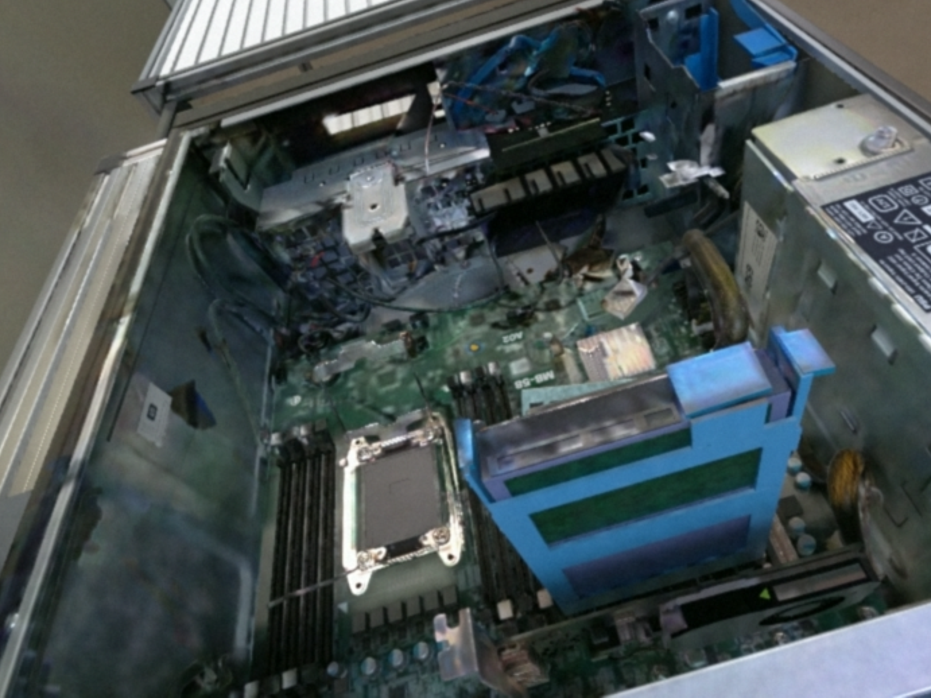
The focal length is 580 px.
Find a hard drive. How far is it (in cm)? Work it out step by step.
Location: (558, 479)
Endpoints: (494, 522), (801, 432)
Size in the image = sqrt((801 - 494)**2 + (522 - 432)**2) = 320 px
True size ~ 10.5 cm
Depth = focal length * true size / size in the image = 580 * 10.5 / 320 = 19.0 cm
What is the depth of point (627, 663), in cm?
28.1
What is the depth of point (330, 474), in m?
0.378
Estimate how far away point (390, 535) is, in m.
0.345
